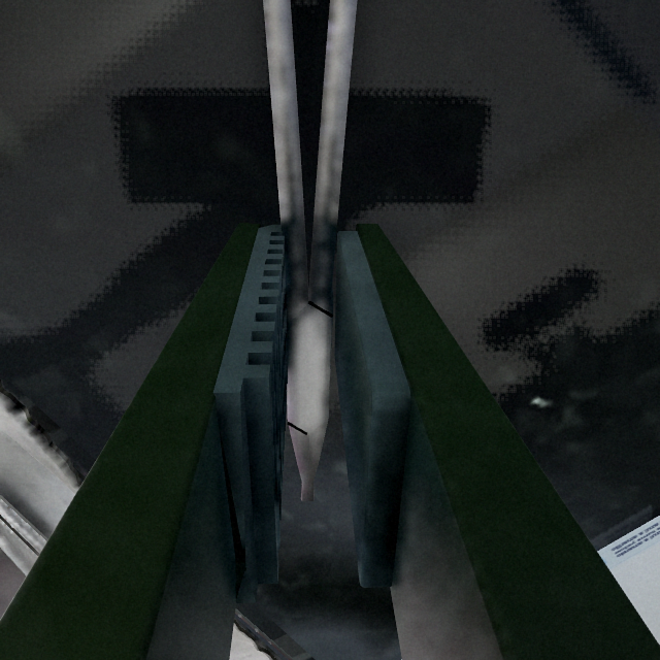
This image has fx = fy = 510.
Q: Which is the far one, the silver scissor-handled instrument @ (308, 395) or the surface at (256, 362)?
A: silver scissor-handled instrument @ (308, 395)
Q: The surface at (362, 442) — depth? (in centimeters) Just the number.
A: 4.7
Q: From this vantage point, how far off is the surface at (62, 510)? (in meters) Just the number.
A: 0.167
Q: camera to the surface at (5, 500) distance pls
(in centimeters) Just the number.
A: 15.8
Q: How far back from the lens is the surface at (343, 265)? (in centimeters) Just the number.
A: 6.7
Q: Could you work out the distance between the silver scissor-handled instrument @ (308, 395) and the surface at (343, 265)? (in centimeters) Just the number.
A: 2.9
